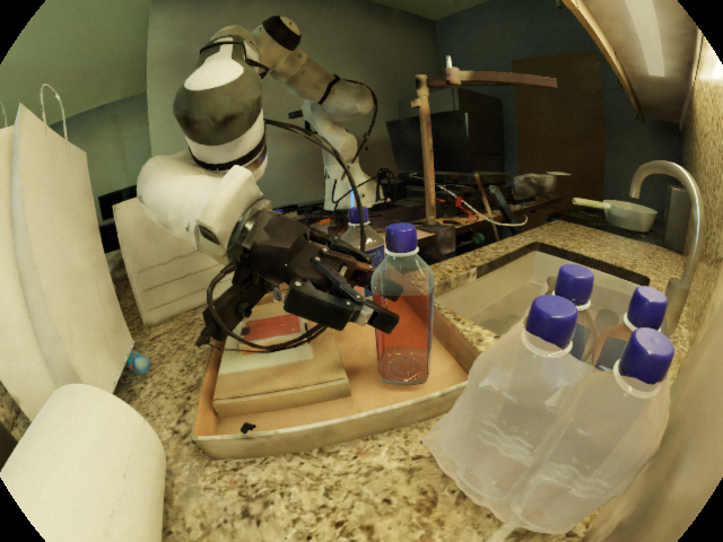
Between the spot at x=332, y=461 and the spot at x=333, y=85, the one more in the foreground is the spot at x=332, y=461.
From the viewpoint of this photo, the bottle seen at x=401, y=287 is 10 inches away.
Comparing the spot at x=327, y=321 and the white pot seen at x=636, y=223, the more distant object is the white pot seen at x=636, y=223.
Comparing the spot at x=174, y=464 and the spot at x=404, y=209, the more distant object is the spot at x=404, y=209.
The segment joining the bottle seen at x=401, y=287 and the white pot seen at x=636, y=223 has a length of 46 inches.
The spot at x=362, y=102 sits 28 inches from the camera.
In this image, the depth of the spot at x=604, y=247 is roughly 27 inches.
